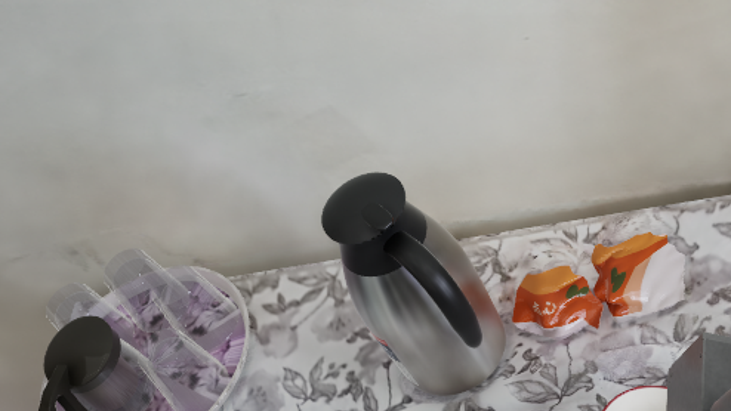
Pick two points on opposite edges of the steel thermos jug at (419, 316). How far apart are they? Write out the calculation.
Actual span ~ 12.6 cm
Opposite edges: (379, 344), (479, 277)
Apparent span = sqrt((479 - 379)**2 + (344 - 277)**2) = 120 px
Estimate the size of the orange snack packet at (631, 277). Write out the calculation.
Actual span ~ 10.2 cm
Opposite edges: (593, 287), (683, 265)
Apparent span = sqrt((683 - 593)**2 + (287 - 265)**2) = 93 px
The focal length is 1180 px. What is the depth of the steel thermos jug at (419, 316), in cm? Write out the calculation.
Distance from the camera = focal length * actual span / apparent span = 1180 * 12.6 / 120 = 123.9 cm
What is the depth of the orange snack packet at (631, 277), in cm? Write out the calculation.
Distance from the camera = focal length * actual span / apparent span = 1180 * 10.2 / 93 = 129.4 cm
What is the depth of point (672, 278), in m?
1.289
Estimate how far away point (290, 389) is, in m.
1.381
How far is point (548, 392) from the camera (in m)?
1.265
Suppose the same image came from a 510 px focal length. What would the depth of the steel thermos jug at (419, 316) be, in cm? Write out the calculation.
Distance from the camera = focal length * actual span / apparent span = 510 * 12.6 / 120 = 53.5 cm
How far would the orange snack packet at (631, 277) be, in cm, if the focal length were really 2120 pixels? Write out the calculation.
Distance from the camera = focal length * actual span / apparent span = 2120 * 10.2 / 93 = 232.5 cm
